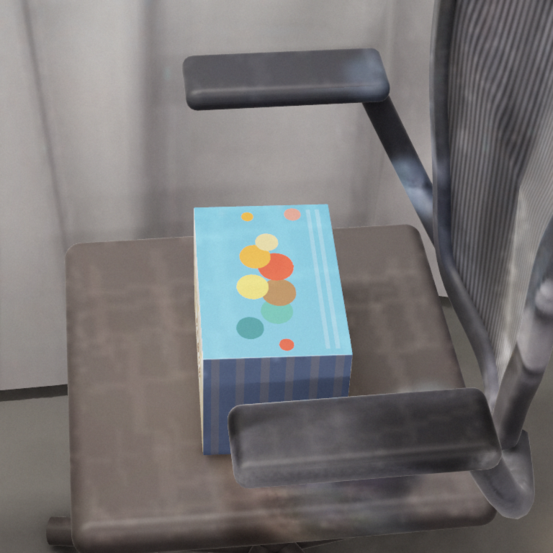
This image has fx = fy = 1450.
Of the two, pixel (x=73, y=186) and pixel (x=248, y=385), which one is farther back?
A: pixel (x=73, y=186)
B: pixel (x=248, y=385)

A

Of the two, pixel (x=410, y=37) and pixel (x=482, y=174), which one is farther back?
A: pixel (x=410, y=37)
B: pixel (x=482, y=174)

A

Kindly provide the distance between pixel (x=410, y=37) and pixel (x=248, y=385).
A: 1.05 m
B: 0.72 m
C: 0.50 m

B

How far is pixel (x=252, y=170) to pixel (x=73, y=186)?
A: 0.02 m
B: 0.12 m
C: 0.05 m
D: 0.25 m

D

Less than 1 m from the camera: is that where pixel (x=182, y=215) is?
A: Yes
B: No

B

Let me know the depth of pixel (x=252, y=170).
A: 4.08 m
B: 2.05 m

B

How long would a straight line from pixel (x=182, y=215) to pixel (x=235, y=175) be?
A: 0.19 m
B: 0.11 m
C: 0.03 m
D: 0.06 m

B

